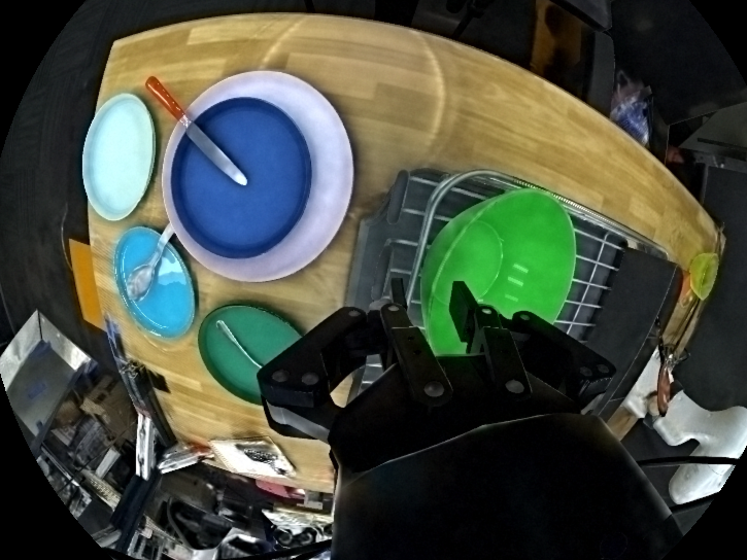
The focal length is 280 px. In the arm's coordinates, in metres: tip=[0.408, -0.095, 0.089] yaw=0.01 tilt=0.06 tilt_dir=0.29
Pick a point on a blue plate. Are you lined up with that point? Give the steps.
Blue plate: at (276, 161)
Spot straight below the gripper: (416, 274)
Error right in the picture ≈ -0.142 m
Error up in the picture ≈ 0.085 m
Picture right, in the arm's axes = (cos(yaw), sin(yaw)) = (cos(0.01), sin(0.01)) = (1.000, 0.010)
Picture up, in the arm's axes = (-sin(yaw), cos(yaw)) = (-0.010, 1.000)
Move = error right * picture right + error up * picture up = -0.142 * (1.000, 0.010) + 0.085 * (-0.010, 1.000) = (-0.143, 0.084) m
Target = tip + move = (0.408, -0.095) + (-0.143, 0.084) = (0.265, -0.011) m
Length of the move = sqrt((-0.143)^2 + 0.084^2) = 0.166 m
Lined up (within 0.02 m)? 0.166 >= 0.02, so no
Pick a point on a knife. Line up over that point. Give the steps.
Knife: at (219, 155)
Spot straight below the gripper: (416, 274)
Error right in the picture ≈ -0.210 m
Error up in the picture ≈ 0.096 m
Picture right, in the arm's axes = (cos(yaw), sin(yaw)) = (cos(0.01), sin(0.01)) = (1.000, 0.010)
Picture up, in the arm's axes = (-sin(yaw), cos(yaw)) = (-0.010, 1.000)
Move = error right * picture right + error up * picture up = -0.210 * (1.000, 0.010) + 0.096 * (-0.010, 1.000) = (-0.211, 0.094) m
Target = tip + move = (0.408, -0.095) + (-0.211, 0.094) = (0.197, -0.001) m
Length of the move = sqrt((-0.211)^2 + 0.094^2) = 0.231 m
Lined up before the move (within 0.02 m)? 0.231 >= 0.02, so no
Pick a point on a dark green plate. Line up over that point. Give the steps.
Dark green plate: at (277, 334)
Spot straight below the gripper: (416, 274)
Error right in the picture ≈ -0.155 m
Error up in the picture ≈ -0.135 m
Picture right, in the arm's axes = (cos(yaw), sin(yaw)) = (cos(0.01), sin(0.01)) = (1.000, 0.010)
Picture up, in the arm's axes = (-sin(yaw), cos(yaw)) = (-0.010, 1.000)
Move = error right * picture right + error up * picture up = -0.155 * (1.000, 0.010) + (-0.135) * (-0.010, 1.000) = (-0.154, -0.137) m
Target = tip + move = (0.408, -0.095) + (-0.154, -0.137) = (0.254, -0.232) m
Length of the move = sqrt((-0.154)^2 + (-0.137)^2) = 0.206 m
Lined up before the move (within 0.02 m)? 0.206 >= 0.02, so no
